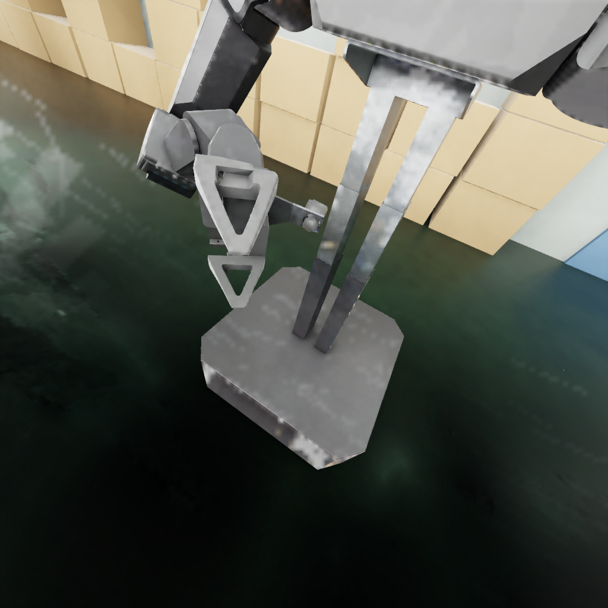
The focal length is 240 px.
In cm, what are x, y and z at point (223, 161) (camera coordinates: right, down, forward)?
(-6.6, -11.6, 19.3)

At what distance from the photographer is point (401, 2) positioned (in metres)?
0.222

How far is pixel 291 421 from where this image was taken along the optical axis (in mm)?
671

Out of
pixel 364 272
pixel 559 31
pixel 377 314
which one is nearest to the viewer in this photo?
pixel 559 31

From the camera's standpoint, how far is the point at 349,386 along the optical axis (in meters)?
0.776

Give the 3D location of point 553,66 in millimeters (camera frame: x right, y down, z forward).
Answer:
(219, -209, 208)

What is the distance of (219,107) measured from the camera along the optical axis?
0.380 metres

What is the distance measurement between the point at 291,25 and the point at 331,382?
0.785 m

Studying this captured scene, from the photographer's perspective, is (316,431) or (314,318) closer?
(316,431)

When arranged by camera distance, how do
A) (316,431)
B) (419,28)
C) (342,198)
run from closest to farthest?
(419,28), (342,198), (316,431)

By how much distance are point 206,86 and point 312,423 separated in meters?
0.761

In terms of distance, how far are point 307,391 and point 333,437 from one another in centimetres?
14.6

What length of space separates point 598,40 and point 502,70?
0.063 metres

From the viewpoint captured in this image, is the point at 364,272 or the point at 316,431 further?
the point at 316,431

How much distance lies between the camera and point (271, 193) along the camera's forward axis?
0.650ft

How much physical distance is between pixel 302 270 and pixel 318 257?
19.90 inches

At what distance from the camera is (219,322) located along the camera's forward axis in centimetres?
83.4

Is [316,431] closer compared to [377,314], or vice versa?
[316,431]

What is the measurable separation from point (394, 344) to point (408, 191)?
0.647 metres

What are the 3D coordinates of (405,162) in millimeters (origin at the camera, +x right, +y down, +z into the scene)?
(172, -238, 400)

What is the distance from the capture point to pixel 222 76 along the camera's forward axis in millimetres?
344

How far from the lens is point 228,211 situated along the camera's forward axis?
25.9 cm

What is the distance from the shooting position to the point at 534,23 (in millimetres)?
195
